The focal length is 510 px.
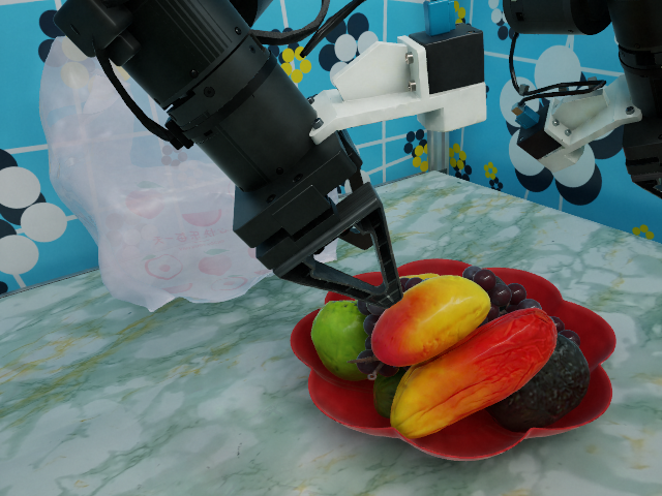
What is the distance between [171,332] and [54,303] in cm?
19.1

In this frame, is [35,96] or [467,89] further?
[35,96]

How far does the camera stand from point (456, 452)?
0.35 metres

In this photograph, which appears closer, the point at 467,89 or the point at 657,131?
the point at 467,89

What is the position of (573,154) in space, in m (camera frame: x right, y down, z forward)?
(0.197, -0.076, 0.419)

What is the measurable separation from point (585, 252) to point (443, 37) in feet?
1.54

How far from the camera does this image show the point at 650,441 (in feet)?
1.21

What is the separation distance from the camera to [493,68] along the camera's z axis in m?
0.84

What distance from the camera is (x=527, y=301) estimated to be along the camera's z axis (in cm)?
39.1

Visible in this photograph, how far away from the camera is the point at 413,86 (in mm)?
252

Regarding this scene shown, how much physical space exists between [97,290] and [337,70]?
0.50 m

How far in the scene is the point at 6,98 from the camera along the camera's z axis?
64.0 cm

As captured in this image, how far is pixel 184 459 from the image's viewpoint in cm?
39.4

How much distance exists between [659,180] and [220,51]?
1.036 ft

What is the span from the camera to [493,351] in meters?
0.32

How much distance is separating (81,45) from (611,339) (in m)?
0.40

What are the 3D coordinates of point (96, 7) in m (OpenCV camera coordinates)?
(-0.088, -0.091, 0.194)

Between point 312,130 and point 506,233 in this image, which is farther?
point 506,233

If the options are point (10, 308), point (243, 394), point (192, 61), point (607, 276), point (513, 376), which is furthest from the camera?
point (10, 308)

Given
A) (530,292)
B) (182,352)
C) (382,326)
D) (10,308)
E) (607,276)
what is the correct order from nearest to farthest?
(382,326)
(530,292)
(182,352)
(607,276)
(10,308)

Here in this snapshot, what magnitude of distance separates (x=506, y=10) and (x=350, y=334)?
269 mm

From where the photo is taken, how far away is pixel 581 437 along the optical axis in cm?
37.6

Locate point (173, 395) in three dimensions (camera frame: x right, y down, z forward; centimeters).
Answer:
(-14.2, 13.2, 46.2)
